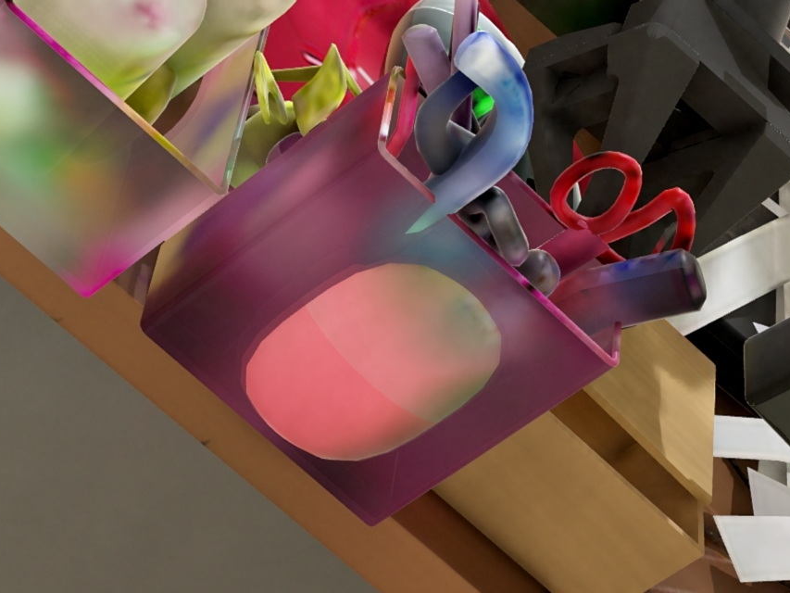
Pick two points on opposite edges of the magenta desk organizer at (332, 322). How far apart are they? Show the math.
Real size ≈ 10.5 cm
Edge pixels: (146, 335), (352, 77)
Size in pixels = √((352 − 146)² + (335 − 77)²) = 330 px
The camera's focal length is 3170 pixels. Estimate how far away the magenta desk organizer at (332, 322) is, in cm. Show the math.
Distance from the camera = focal length × real size ÷ size in pixels = 3170 × 10.5 ÷ 330 = 100.9 cm
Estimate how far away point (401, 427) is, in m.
0.948
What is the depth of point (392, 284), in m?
0.919
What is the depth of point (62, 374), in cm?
108.4
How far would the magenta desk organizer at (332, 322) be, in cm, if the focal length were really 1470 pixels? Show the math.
Distance from the camera = focal length × real size ÷ size in pixels = 1470 × 10.5 ÷ 330 = 46.8 cm
